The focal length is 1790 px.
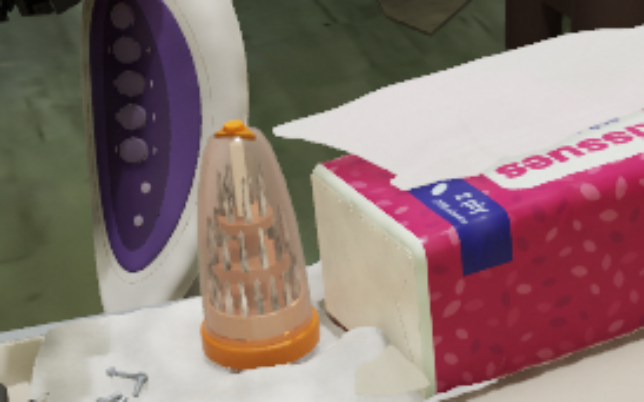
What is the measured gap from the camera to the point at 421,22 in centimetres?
272.5

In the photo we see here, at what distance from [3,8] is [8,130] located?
5.296 feet

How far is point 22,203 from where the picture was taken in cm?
229.9

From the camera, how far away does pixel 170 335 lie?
83.6 cm

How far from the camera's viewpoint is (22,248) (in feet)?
7.157

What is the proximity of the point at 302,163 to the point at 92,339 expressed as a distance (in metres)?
1.484

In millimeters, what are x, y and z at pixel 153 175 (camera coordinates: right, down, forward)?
(-90, -14, 960)

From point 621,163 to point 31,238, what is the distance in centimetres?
151.0

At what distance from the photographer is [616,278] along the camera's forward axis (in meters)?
0.784

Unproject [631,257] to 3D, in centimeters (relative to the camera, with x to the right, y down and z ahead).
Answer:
(13.4, 2.5, 78.3)

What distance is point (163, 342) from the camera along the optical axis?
828mm

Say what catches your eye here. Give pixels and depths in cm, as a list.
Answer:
- cone case [257, 360]: 80.2 cm
- white sheet [365, 356]: 77.6 cm
- pink tissue pack [445, 255]: 73.8 cm
- protruding tissue sheet [445, 104]: 80.3 cm

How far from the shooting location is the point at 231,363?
0.806 meters

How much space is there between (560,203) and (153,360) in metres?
0.201

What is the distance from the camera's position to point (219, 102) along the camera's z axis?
955 mm
